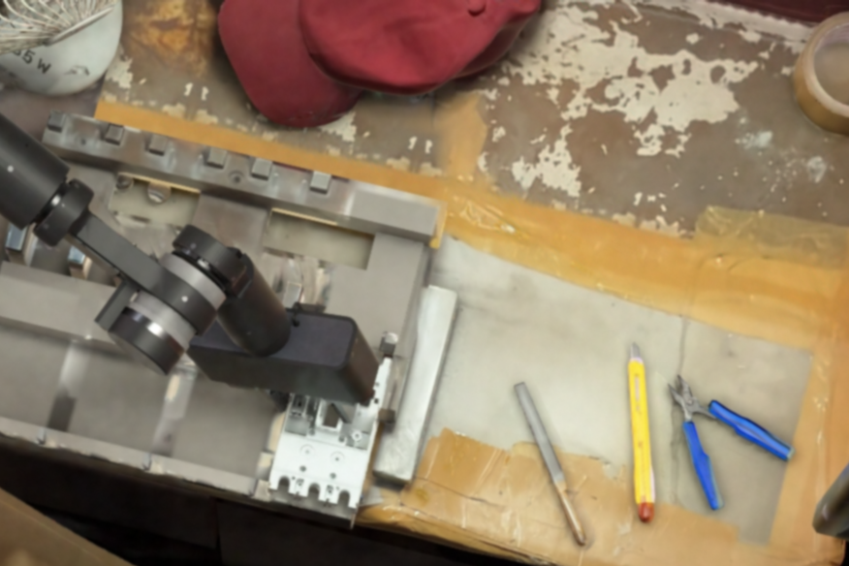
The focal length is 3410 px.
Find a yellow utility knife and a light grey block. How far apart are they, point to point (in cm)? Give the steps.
Yellow utility knife: at (646, 494), depth ≈ 285.3 cm
Light grey block: at (428, 348), depth ≈ 287.1 cm
Offset across the image ≈ 21.9 cm
Depth offset = 287.1 − 285.3 = 1.8 cm
Distance = √(offset across the image² + depth offset²) = √(21.9² + 1.8²) = 22.0 cm
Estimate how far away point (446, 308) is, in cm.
287.8
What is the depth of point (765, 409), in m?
2.879
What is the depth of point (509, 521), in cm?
286.3
